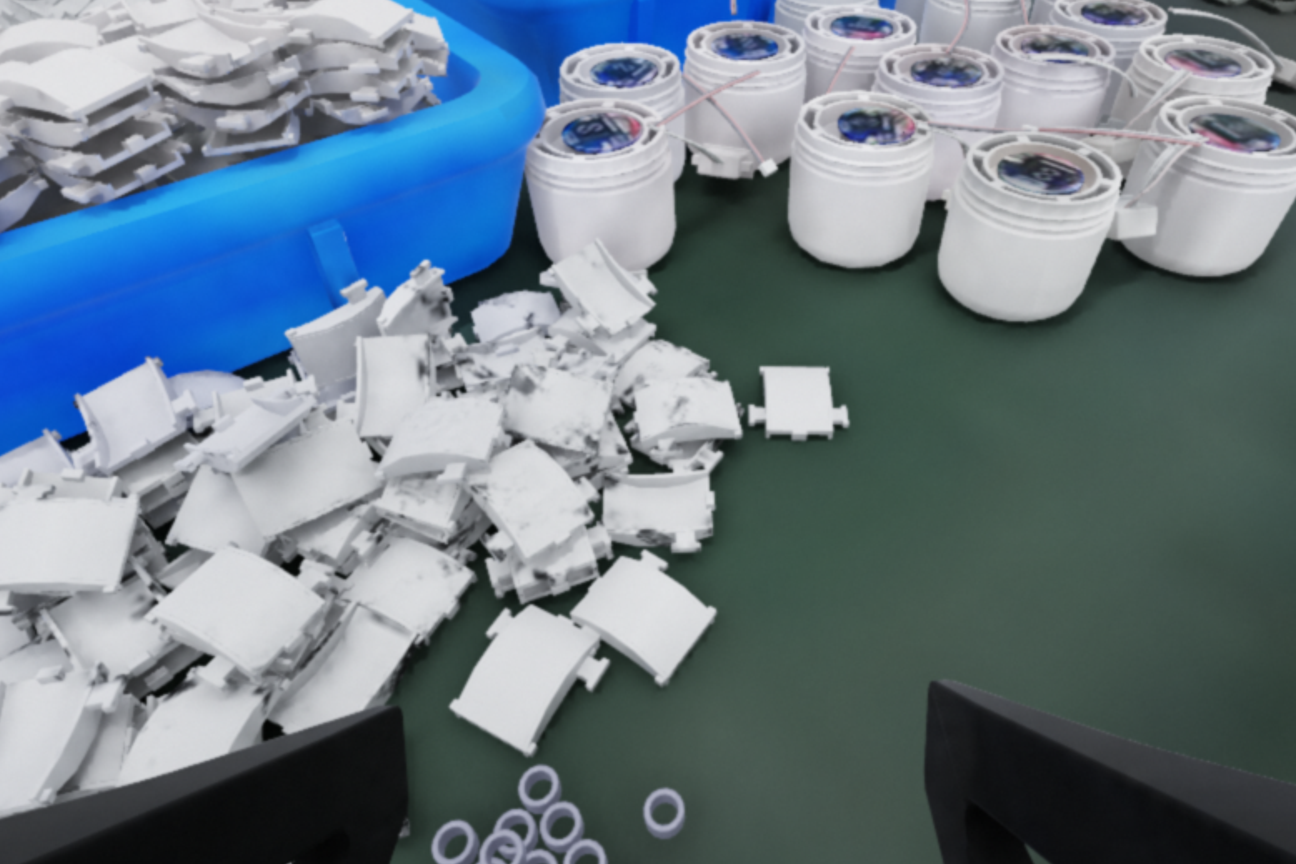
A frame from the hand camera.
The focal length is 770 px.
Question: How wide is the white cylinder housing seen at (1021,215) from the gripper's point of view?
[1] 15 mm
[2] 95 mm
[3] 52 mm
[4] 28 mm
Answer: [3] 52 mm

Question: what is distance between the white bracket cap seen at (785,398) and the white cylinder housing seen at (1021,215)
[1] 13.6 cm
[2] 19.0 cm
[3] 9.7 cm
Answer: [3] 9.7 cm

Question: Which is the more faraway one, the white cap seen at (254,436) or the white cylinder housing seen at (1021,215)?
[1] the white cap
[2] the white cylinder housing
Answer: [2] the white cylinder housing

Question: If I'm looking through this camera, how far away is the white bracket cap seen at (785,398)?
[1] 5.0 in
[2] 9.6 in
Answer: [2] 9.6 in

